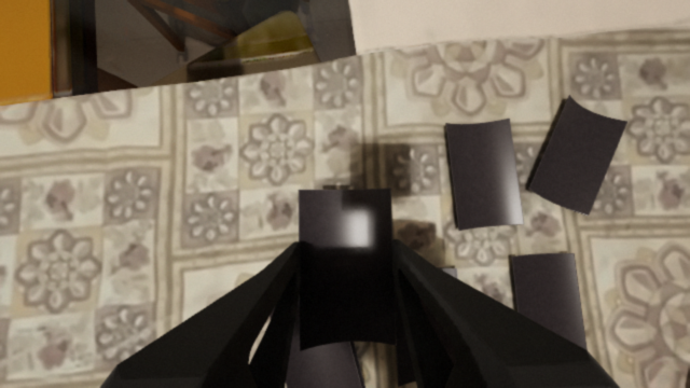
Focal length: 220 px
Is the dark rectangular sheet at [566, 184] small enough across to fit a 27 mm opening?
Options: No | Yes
No
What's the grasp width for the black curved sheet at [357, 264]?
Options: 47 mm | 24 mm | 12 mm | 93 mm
47 mm
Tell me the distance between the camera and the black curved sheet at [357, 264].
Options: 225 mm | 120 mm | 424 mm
120 mm
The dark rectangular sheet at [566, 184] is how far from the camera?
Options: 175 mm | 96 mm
175 mm
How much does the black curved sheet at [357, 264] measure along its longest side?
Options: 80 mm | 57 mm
80 mm
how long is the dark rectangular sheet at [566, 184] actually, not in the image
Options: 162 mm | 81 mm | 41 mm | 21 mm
81 mm
